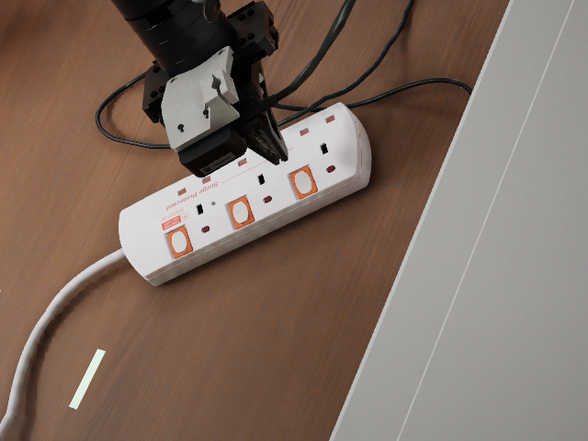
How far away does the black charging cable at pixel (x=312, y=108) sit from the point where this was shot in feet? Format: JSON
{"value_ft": 4.1}
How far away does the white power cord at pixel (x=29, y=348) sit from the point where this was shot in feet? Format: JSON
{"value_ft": 4.3}
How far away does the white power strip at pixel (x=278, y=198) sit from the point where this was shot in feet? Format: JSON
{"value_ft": 4.1}
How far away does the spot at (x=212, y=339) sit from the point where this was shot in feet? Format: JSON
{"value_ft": 4.1}
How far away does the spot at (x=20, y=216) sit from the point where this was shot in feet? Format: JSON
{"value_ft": 4.5}
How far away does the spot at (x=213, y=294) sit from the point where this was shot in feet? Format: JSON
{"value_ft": 4.1}
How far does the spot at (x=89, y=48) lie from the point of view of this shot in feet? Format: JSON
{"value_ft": 4.7}
